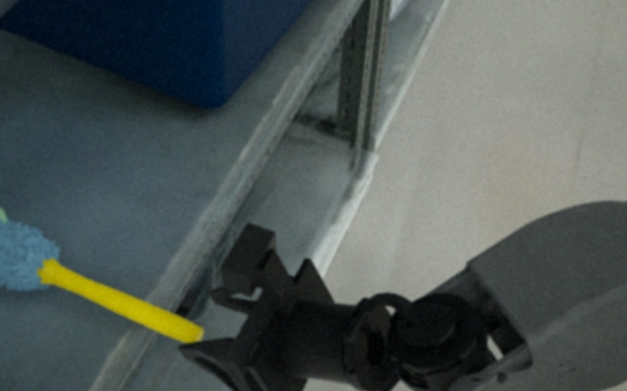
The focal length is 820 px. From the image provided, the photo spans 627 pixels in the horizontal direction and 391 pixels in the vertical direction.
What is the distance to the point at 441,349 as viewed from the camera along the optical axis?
1.750ft

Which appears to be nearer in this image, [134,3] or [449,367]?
[449,367]

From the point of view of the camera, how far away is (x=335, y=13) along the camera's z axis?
1005 millimetres

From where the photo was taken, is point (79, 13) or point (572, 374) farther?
point (79, 13)

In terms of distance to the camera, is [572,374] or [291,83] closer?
[572,374]

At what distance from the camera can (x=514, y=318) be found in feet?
1.74

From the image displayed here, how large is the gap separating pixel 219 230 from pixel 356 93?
587 mm

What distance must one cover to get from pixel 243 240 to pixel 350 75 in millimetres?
798

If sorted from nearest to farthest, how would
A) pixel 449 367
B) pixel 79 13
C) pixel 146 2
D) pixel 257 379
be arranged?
1. pixel 449 367
2. pixel 257 379
3. pixel 146 2
4. pixel 79 13

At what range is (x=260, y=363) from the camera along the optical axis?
1.929 feet

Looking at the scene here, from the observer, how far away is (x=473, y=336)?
1.740ft

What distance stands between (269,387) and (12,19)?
57.6cm

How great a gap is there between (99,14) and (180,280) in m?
0.30

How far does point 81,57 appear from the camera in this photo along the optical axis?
92.4 cm

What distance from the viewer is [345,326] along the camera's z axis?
58.2 cm

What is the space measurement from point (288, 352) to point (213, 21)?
347 mm

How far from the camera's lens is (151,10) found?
0.81 metres

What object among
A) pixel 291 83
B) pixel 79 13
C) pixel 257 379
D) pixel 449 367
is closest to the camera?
pixel 449 367

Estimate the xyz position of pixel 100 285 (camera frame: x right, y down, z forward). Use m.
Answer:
(-0.183, 0.078, 0.707)

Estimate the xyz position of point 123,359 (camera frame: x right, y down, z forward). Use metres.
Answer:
(-0.160, 0.137, 0.692)

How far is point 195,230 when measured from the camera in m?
0.79

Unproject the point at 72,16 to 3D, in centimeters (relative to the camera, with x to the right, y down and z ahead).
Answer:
(-26.1, -19.4, 87.4)

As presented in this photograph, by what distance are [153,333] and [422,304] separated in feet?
0.93
